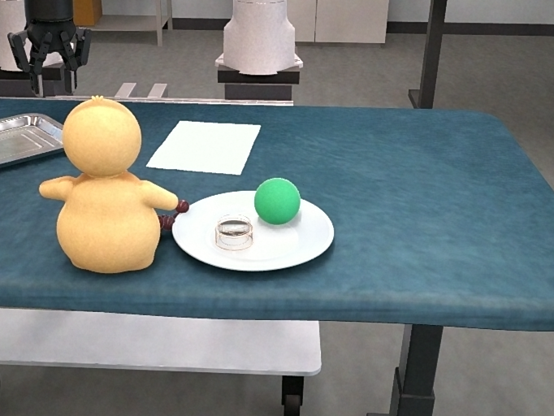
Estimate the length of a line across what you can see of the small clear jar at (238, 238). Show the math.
True span ≈ 4.6 cm
Opposite edges: (215, 238), (252, 238)
Span in the image = 252 - 215 = 37 px
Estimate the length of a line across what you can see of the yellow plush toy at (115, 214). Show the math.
True span ≈ 18.9 cm
Opposite edges: (65, 120), (143, 268)
Span in the image = √((143 - 65)² + (268 - 120)²) = 167 px
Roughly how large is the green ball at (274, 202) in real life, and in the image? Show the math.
True span ≈ 6.0 cm
Opposite edges: (260, 217), (293, 184)
Span in the image = √((293 - 260)² + (217 - 184)²) = 47 px
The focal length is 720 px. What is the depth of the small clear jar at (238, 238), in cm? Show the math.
Distance from the camera = focal length · true span / span in the image = 720 · 4.6 / 37 = 89.5 cm
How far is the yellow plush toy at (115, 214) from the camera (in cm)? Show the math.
Distance from the camera = focal length · true span / span in the image = 720 · 18.9 / 167 = 81.5 cm
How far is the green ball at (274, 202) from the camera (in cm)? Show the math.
Distance from the camera = focal length · true span / span in the image = 720 · 6.0 / 47 = 91.9 cm
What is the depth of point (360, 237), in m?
0.92
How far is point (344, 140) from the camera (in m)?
1.21
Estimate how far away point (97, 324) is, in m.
1.69
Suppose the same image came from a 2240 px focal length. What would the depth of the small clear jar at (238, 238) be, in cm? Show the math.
Distance from the camera = focal length · true span / span in the image = 2240 · 4.6 / 37 = 278.5 cm
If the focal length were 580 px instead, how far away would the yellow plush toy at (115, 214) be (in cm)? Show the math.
Distance from the camera = focal length · true span / span in the image = 580 · 18.9 / 167 = 65.6 cm
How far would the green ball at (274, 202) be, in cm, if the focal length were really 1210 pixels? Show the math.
Distance from the camera = focal length · true span / span in the image = 1210 · 6.0 / 47 = 154.5 cm
